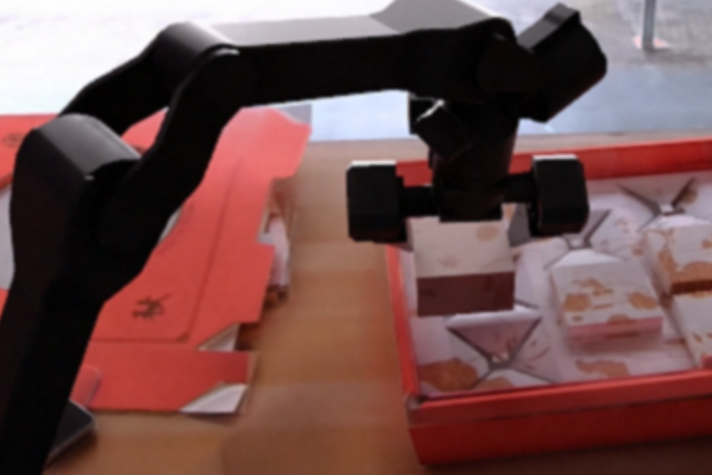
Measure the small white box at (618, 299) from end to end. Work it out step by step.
Real size ≈ 8.7 cm
Edges: (557, 306), (654, 295)
Size in the image = sqrt((654 - 557)^2 + (306 - 295)^2) = 98 px
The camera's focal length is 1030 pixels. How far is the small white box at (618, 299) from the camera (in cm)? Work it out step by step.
Depth = focal length * real size / size in the image = 1030 * 8.7 / 98 = 91.4 cm
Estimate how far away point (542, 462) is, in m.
0.841
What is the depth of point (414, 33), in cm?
61.3
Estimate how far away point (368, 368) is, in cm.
92.9
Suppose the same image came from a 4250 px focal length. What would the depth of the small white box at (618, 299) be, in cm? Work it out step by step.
Depth = focal length * real size / size in the image = 4250 * 8.7 / 98 = 377.3 cm
